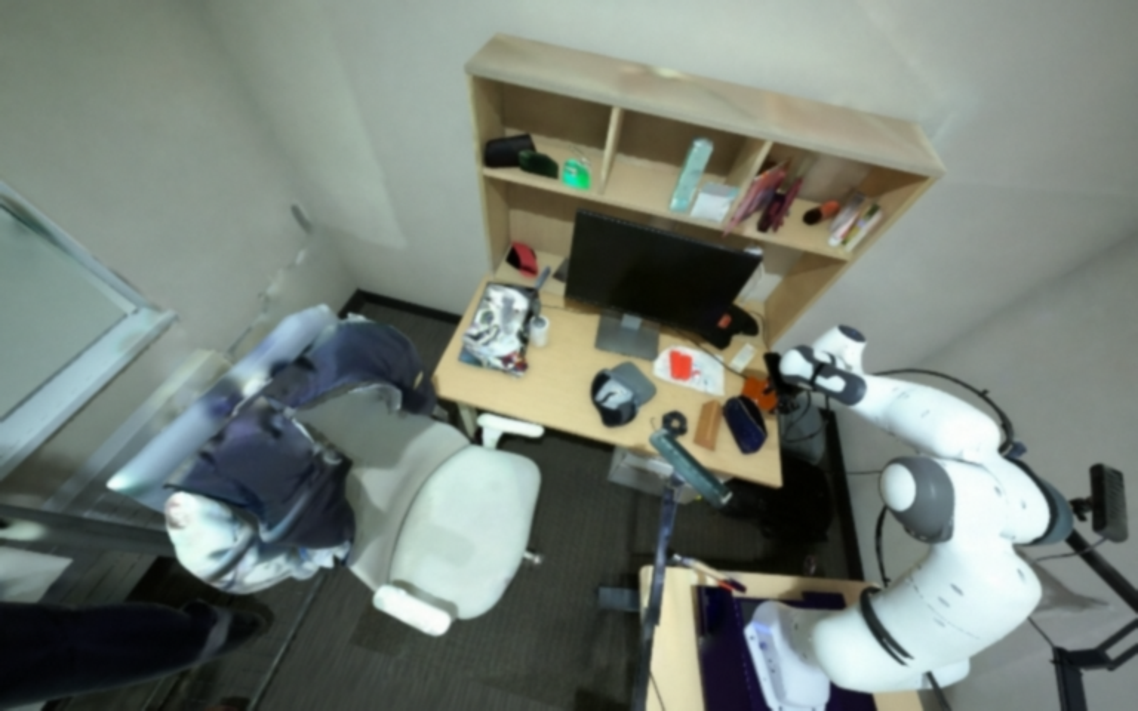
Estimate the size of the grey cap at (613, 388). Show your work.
Actual size ≈ 19.6 cm
Endpoints: (597, 372), (637, 413)
Size in the image = √((637 - 597)² + (413 - 372)²) = 57 px
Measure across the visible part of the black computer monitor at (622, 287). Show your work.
Actual size ≈ 52.8 cm
Endpoints: (567, 273), (724, 314)
Size in the image = √((724 - 567)² + (314 - 273)²) = 162 px
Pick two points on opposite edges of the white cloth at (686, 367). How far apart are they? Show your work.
Actual size ≈ 25.8 cm
Endpoints: (656, 360), (722, 376)
Size in the image = √((722 - 656)² + (376 - 360)²) = 68 px
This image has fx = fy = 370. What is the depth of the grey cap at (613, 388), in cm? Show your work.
Depth = focal length · actual size / size in the image = 370 · 19.6 / 57 = 127.2 cm
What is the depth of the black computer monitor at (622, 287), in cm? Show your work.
Depth = focal length · actual size / size in the image = 370 · 52.8 / 162 = 120.6 cm
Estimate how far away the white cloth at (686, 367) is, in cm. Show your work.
Depth = focal length · actual size / size in the image = 370 · 25.8 / 68 = 140.4 cm
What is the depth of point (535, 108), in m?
1.181
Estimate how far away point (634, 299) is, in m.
1.254
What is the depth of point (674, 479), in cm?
71.4
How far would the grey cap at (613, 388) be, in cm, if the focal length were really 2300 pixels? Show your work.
Depth = focal length · actual size / size in the image = 2300 · 19.6 / 57 = 790.9 cm
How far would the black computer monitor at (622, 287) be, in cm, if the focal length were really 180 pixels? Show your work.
Depth = focal length · actual size / size in the image = 180 · 52.8 / 162 = 58.7 cm
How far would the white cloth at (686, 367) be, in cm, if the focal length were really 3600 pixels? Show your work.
Depth = focal length · actual size / size in the image = 3600 · 25.8 / 68 = 1365.9 cm
